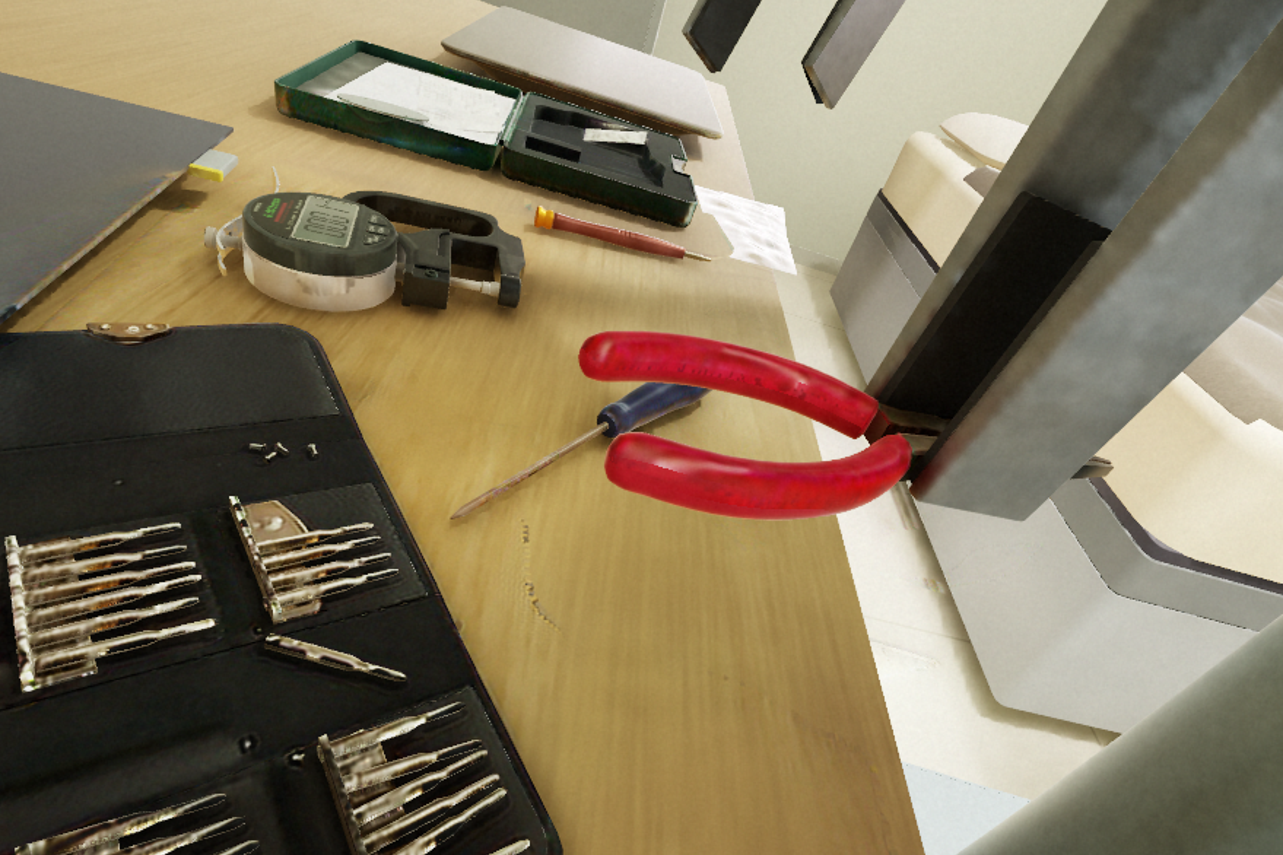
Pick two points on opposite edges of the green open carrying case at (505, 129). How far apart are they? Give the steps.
Physical size ~ 27.0 cm
Edge pixels: (294, 70), (692, 182)
Size in the image = sqrt((692 - 294)**2 + (182 - 70)**2) = 413 px
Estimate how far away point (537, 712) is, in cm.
16.7
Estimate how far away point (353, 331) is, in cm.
26.8
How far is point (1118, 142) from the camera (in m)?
0.122
